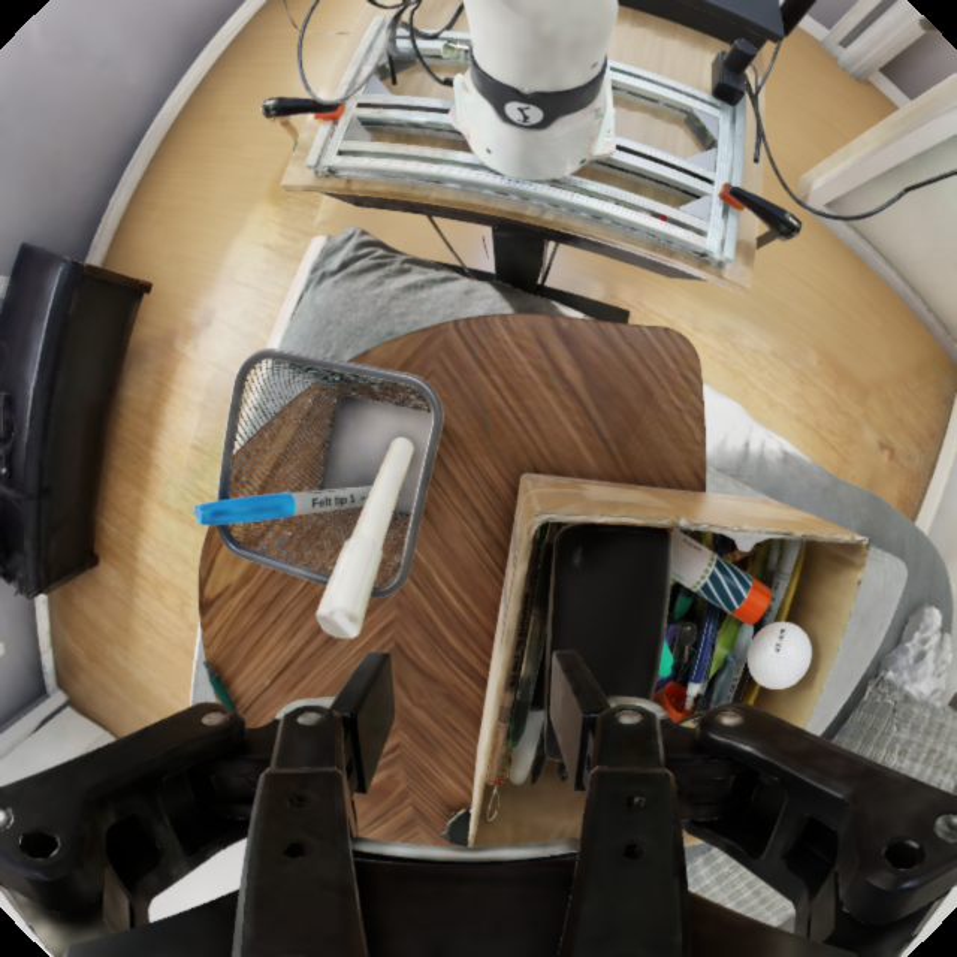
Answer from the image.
**Question:** how much left or right till im lined up with the white ball near (784, 664)
Use cm. Leave out the unit. Positive means right.
**Answer:** +17.6

**Question:** If the end effector wanted to touch the spot at (485, 522), how should it shift along each of its own axes? Use cm. Leave out the unit. Positive means right and up and forward.
**Answer:** [+0.6, +3.2, +17.4]

**Question:** Going 5 cm along the direction the fingers point: short of the glue stick near (743, 604) still?
**Answer:** Yes

**Question:** How far does the TCP still need to travel forward to reach the level of the white ball near (784, 664)? Use cm. Leave out the unit.
**Answer:** 7.9

**Question:** Is moving up or moving down in the wrist cam view what aims the gripper at the white ball near (784, 664)?
**Answer:** down

**Question:** Tell me the sideways distance I'd have to cover to line up with the spot at (555, 812). Use cm. Leave out the unit. Positive means right.
**Answer:** +5.6

**Question:** Please estimate the fingertips' distance from the mesh container near (352, 419). Use cm. Leave out the unit.
**Answer:** 20.9

